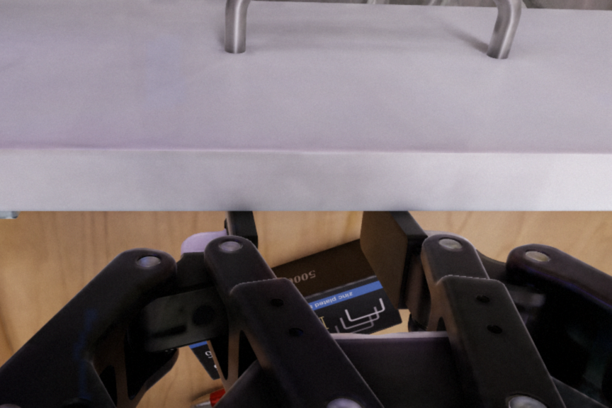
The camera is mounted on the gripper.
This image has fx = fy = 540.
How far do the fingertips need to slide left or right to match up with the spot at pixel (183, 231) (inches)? 1.8 to the left
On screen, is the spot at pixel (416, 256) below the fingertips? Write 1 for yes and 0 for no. 1
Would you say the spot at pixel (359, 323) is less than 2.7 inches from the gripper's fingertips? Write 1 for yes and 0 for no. 0
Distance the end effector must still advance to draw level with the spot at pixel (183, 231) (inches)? 3.7
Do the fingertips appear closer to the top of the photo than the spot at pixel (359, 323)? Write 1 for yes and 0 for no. 1
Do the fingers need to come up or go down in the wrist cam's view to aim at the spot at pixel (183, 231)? down
